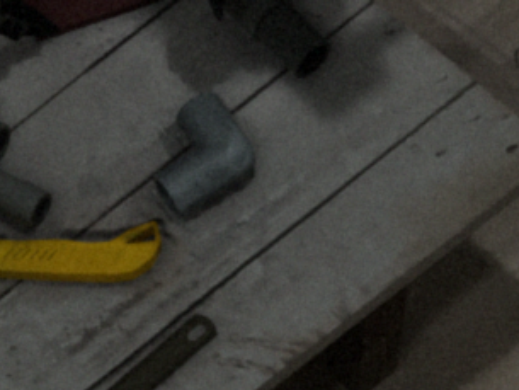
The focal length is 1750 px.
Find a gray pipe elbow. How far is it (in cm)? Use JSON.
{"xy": [189, 179], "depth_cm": 99.5}
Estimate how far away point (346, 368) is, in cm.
118.4
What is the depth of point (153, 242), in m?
0.994
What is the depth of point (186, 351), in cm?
97.9
